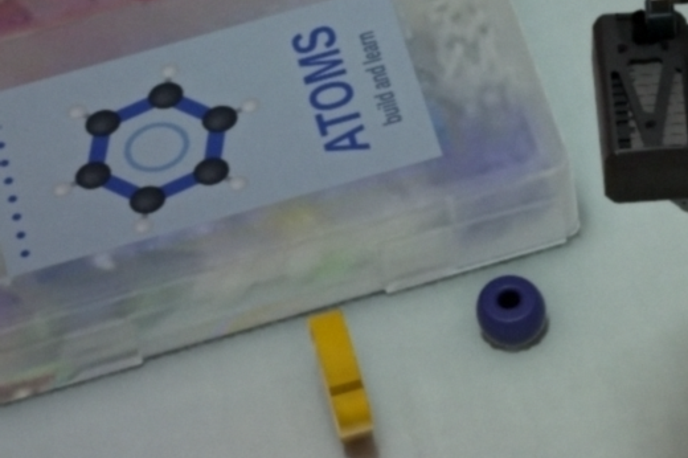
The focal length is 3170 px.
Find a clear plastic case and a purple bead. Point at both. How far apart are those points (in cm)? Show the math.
Clear plastic case: at (347, 64), depth ≈ 138.0 cm
Purple bead: at (520, 320), depth ≈ 133.0 cm
Offset across the image ≈ 13.3 cm
Depth offset = 138.0 - 133.0 = 5.0 cm
Straight-line distance = √(offset across the image² + depth offset²) = √(13.3² + 5.0²) = 14.2 cm
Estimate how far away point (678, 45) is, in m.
1.100
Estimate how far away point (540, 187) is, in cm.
134.0
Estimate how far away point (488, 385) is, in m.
1.335
